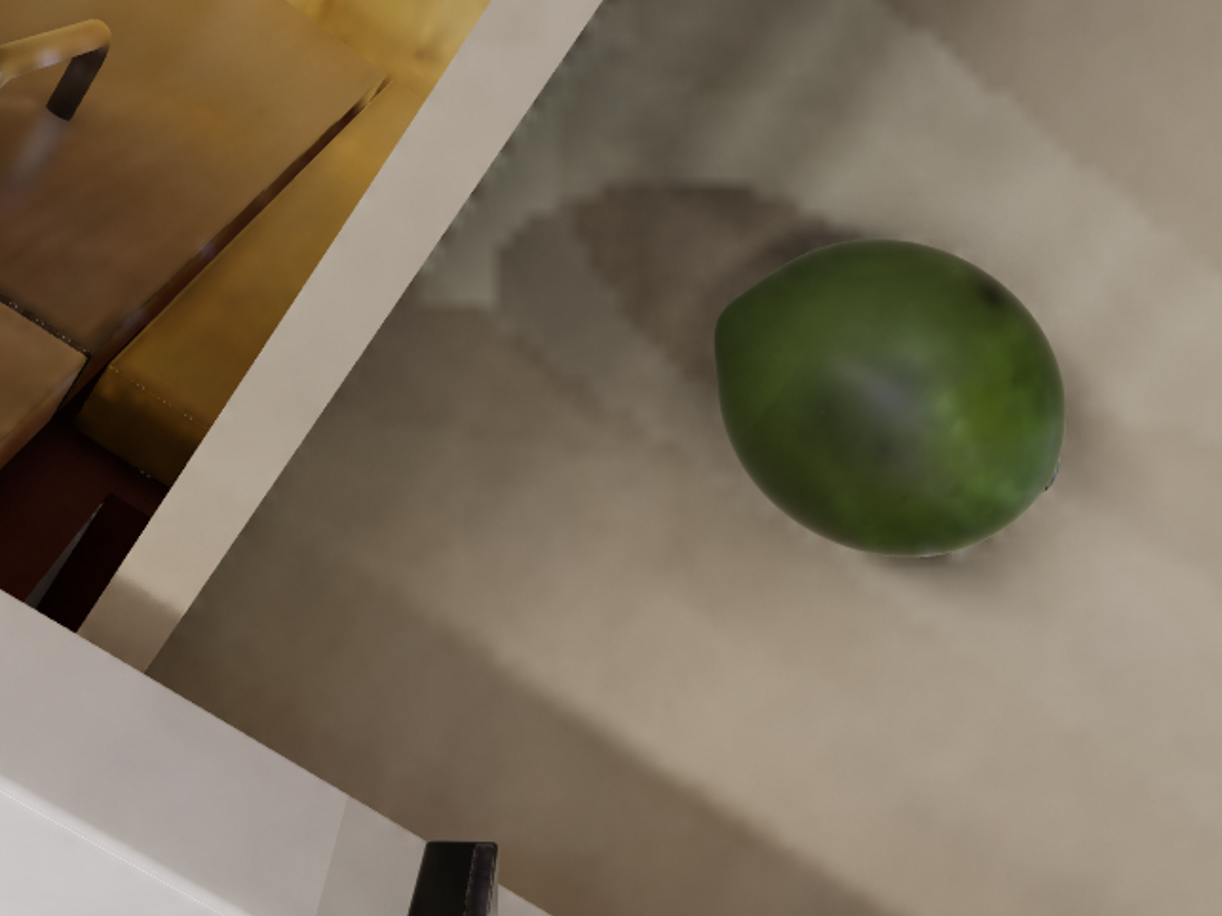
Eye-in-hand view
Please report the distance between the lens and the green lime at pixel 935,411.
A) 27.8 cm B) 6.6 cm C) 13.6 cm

A

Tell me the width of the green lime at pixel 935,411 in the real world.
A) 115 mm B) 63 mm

B

